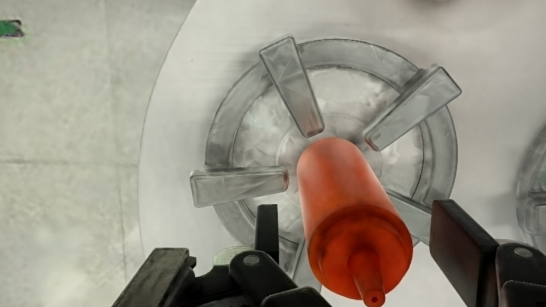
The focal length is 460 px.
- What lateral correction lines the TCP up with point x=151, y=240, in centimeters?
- Probably 10 centimeters left.
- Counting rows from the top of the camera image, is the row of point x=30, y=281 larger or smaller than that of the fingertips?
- The row number is larger for point x=30, y=281.
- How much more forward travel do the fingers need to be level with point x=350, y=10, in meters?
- Around 0.08 meters forward.
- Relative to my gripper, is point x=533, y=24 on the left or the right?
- For point x=533, y=24, it's right.
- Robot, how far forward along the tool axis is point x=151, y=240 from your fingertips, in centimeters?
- It's 8 centimeters.
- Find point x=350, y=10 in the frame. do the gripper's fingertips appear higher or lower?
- The gripper's fingertips are lower in the frame.
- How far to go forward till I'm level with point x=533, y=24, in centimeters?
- Something like 8 centimeters.
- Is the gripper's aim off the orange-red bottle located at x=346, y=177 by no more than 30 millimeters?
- Yes
